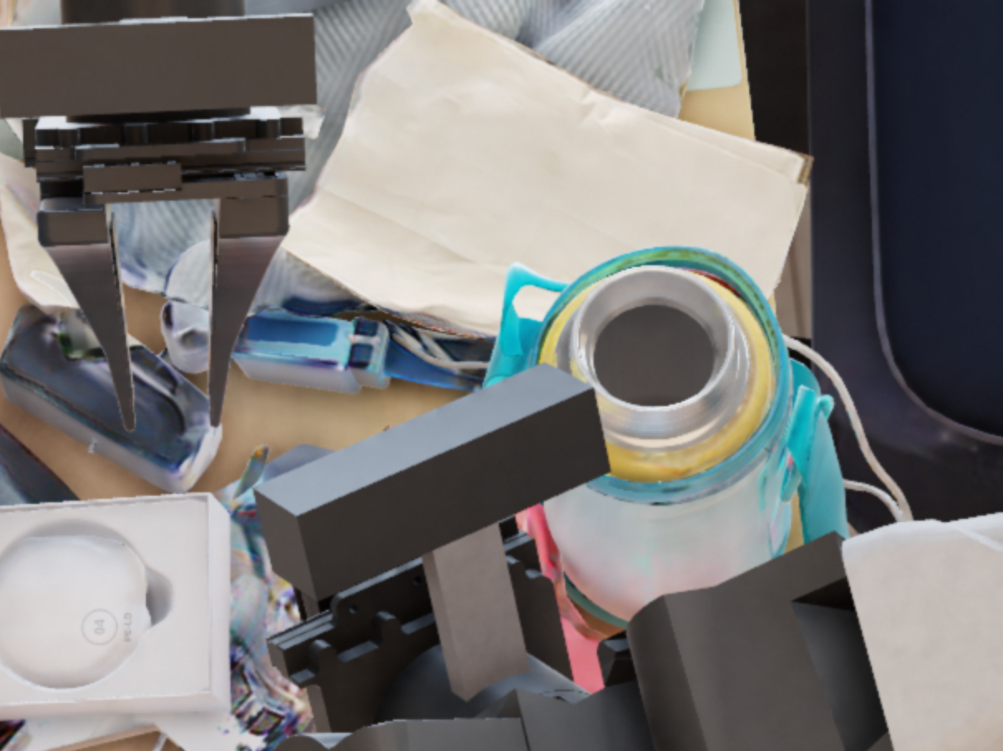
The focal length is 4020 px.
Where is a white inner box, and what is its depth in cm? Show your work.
Pixel: (150, 680)
Endpoints: (66, 502), (80, 715)
Size in the image = sqrt((80 - 66)**2 + (715 - 502)**2) = 213 px
Actual size ~ 7.5 cm
Depth = focal length * actual size / size in the image = 4020 * 7.5 / 213 = 141.5 cm
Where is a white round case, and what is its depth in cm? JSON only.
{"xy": [73, 589], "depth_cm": 139.3}
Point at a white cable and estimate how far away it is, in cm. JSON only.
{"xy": [857, 430], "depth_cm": 146.3}
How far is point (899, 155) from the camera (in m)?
1.739
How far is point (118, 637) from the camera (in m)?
1.387
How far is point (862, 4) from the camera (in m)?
1.822
